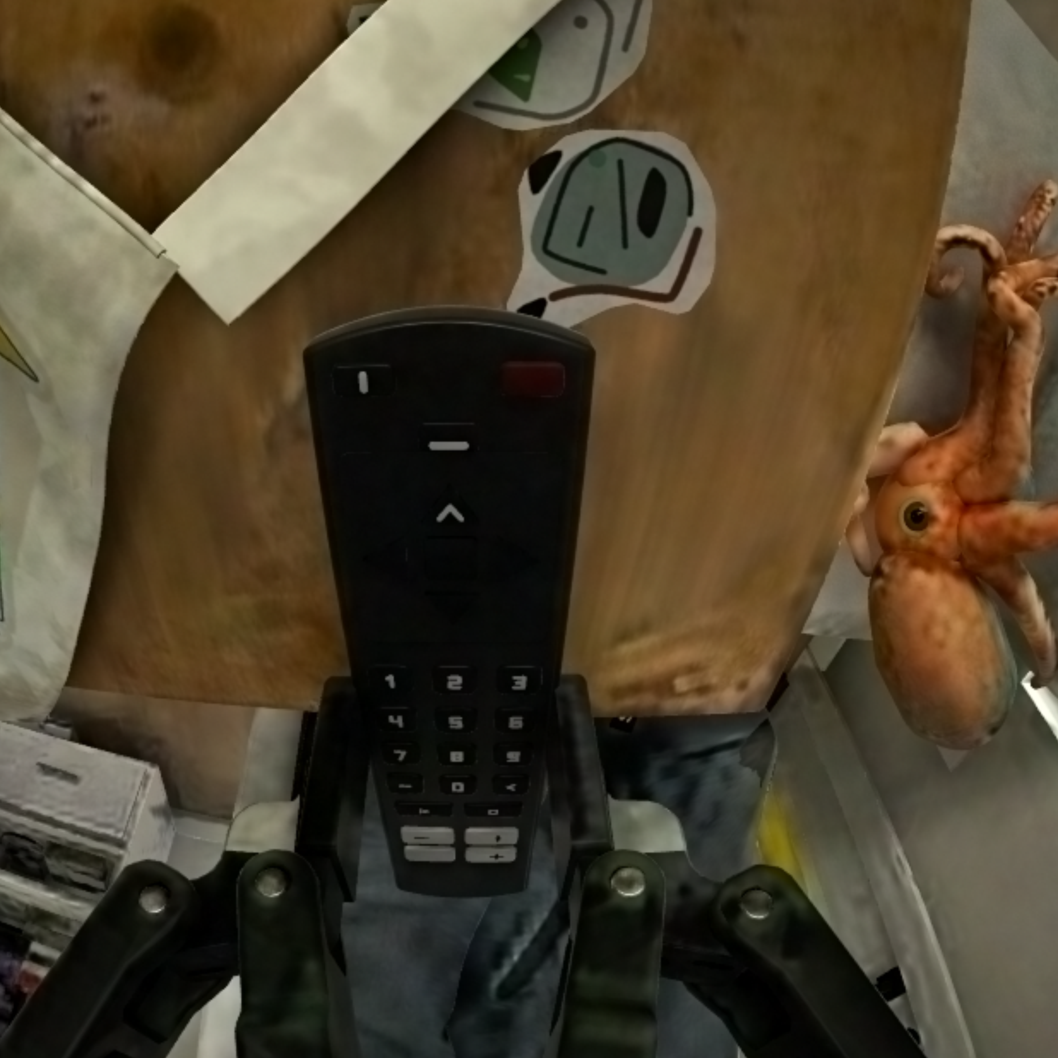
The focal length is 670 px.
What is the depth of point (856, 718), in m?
1.32
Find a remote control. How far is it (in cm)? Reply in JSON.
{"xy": [454, 725], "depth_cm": 11.8}
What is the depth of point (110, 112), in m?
0.11
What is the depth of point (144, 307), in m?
0.11
